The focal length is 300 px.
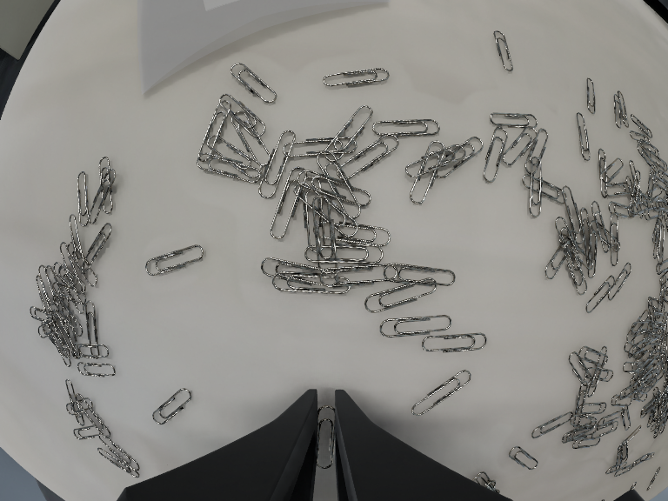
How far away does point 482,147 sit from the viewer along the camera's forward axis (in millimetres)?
111

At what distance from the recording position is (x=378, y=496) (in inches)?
1.18

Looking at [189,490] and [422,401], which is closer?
[189,490]

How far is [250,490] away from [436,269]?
95 millimetres

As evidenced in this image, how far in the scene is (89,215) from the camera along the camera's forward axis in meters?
0.108

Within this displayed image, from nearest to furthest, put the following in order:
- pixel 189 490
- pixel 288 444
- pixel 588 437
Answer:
pixel 189 490
pixel 288 444
pixel 588 437

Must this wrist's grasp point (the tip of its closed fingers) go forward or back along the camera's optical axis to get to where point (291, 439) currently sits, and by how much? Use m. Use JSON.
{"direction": "back", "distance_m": 0.045}

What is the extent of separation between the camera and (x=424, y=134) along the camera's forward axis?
110 millimetres

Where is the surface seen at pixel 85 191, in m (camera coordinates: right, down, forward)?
(-0.119, -0.028, 0.109)

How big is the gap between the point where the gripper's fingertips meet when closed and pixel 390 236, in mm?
64

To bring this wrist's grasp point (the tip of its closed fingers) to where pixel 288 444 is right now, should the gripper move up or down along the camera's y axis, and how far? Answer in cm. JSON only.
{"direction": "up", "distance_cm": 1.7}

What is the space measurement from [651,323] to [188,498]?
0.226 meters

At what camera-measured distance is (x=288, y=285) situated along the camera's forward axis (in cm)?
10.7

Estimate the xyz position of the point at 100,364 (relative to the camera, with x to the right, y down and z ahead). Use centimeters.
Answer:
(-11.0, 5.4, 10.5)

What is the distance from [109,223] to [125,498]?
121 millimetres

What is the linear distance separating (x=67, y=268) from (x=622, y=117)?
12.70 inches

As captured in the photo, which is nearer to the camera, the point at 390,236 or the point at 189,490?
the point at 189,490

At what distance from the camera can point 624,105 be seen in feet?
0.373

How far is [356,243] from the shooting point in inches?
4.27

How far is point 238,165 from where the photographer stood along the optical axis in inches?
4.29

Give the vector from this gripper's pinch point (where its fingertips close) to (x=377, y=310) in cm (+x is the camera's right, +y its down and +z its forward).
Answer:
(1.8, -3.1, 1.2)

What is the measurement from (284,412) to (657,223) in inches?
8.98

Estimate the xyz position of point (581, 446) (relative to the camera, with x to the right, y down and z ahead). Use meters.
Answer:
(0.142, 0.112, 0.104)

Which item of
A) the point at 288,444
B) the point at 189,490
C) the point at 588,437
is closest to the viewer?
the point at 189,490

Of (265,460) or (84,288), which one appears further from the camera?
(84,288)

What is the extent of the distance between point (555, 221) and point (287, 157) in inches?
4.63

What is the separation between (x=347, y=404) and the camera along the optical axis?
0.243 feet
